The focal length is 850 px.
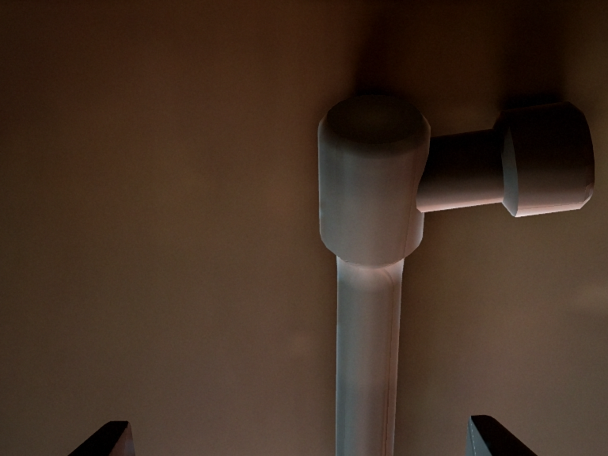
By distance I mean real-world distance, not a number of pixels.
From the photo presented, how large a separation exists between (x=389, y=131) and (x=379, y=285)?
0.027 m

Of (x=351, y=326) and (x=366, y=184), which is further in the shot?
(x=351, y=326)

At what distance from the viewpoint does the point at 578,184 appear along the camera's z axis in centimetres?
11.6

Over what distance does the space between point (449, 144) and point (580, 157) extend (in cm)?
1.8

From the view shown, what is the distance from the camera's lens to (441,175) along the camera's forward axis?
0.119m

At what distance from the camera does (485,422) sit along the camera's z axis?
4.27 inches

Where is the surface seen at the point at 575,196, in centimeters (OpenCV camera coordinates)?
(3.8, -0.4, 11.8)

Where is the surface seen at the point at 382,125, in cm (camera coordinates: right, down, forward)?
(1.1, -1.4, 11.7)

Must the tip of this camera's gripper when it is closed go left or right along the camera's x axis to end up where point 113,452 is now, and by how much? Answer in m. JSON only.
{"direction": "left", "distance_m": 0.023}

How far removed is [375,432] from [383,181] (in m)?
0.057

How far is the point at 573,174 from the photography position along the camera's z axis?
11.6cm

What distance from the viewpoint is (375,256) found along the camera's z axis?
124mm

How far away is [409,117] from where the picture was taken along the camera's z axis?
11.9cm

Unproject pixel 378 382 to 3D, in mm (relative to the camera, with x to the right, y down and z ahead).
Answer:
(13, 27, 145)

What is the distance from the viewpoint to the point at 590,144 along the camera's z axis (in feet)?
0.380

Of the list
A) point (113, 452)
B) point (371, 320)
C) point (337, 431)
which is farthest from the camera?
point (337, 431)

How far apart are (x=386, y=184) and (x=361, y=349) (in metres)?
0.036

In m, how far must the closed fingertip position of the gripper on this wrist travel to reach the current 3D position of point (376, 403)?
0.035

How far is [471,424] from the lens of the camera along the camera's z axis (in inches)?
4.36

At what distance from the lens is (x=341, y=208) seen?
12.1 cm

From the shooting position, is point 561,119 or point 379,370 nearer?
point 561,119

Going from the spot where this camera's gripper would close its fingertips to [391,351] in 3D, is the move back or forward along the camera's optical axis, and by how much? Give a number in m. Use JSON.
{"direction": "forward", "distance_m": 0.026}

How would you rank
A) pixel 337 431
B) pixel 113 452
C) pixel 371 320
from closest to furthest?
pixel 113 452 < pixel 371 320 < pixel 337 431

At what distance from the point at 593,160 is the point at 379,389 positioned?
55 mm

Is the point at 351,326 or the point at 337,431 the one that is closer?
the point at 351,326

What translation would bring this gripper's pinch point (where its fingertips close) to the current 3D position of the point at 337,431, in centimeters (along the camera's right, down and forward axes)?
(0.7, 0.7, 4.2)
